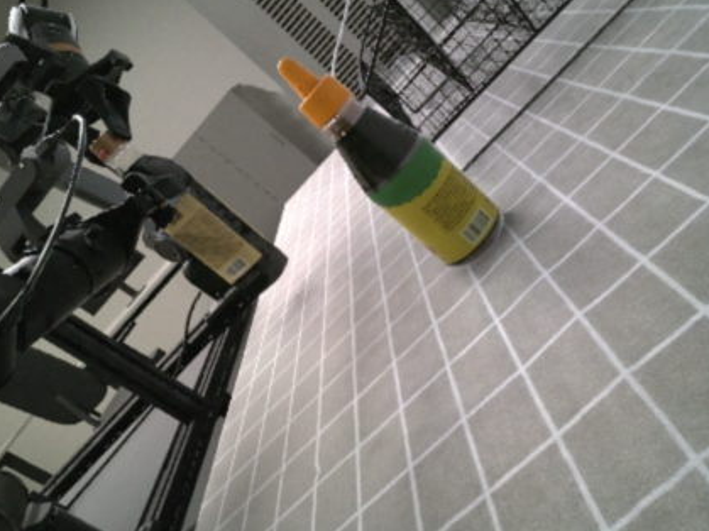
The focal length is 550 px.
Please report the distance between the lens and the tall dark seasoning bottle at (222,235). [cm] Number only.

63.4

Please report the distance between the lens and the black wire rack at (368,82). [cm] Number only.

47.0

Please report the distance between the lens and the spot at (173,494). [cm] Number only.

66.2

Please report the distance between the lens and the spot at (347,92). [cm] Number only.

34.4

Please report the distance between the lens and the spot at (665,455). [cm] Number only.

18.2

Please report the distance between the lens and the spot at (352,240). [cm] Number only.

65.3

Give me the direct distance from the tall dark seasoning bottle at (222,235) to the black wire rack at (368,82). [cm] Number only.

26.0

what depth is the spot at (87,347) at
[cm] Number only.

72.0

